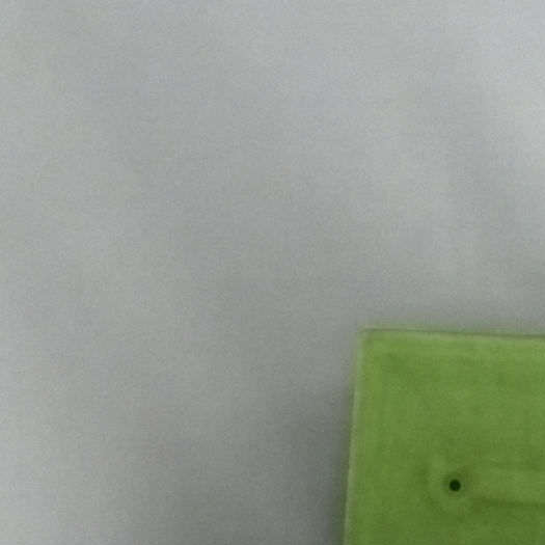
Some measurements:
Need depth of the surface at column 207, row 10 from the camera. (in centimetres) The surface at column 207, row 10 lies at roughly 31.6 cm from the camera.
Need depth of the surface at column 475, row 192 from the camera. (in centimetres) The surface at column 475, row 192 lies at roughly 29.1 cm from the camera.
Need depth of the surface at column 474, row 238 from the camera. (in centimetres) The surface at column 474, row 238 lies at roughly 28.9 cm from the camera.
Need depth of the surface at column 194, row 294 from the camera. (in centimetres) The surface at column 194, row 294 lies at roughly 29.9 cm from the camera.
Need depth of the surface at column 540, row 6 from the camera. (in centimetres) The surface at column 540, row 6 lies at roughly 30.0 cm from the camera.
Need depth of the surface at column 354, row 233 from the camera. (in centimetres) The surface at column 354, row 233 lies at roughly 29.5 cm from the camera.
